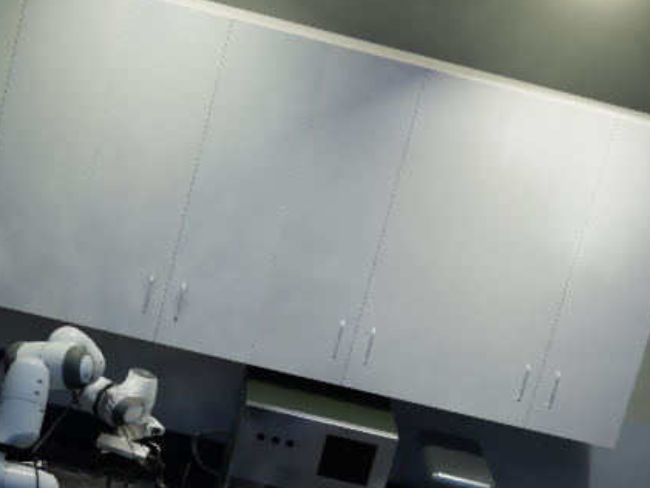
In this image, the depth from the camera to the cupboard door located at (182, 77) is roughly 4.44 m.
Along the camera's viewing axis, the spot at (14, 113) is 4.44 m out.
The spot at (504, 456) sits 5.07 m from the camera.
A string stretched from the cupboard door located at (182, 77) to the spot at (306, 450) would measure 1.04 m.
